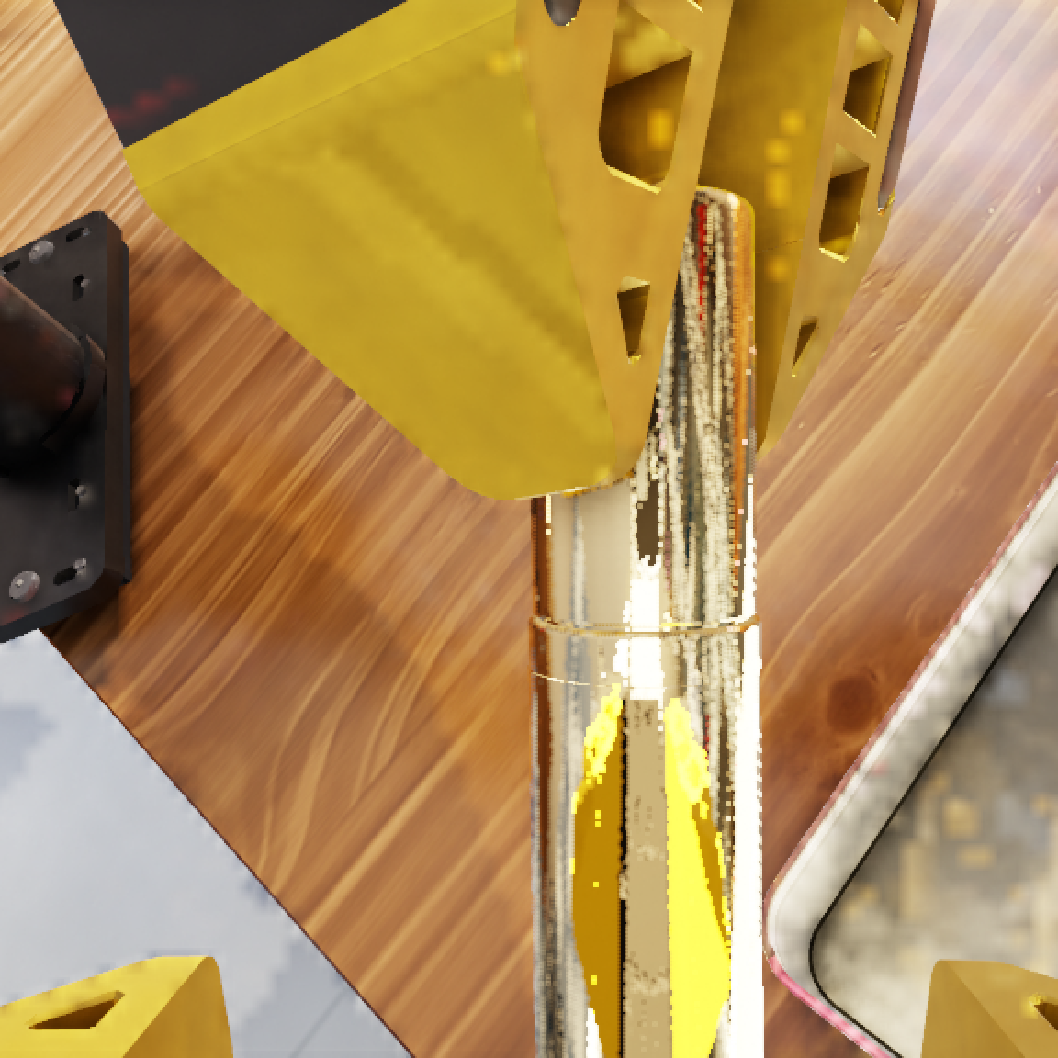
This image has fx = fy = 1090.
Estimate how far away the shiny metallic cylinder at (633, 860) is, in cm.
9.4
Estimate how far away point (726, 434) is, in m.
0.09
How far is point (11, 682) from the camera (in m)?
1.45
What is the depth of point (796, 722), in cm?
29.4
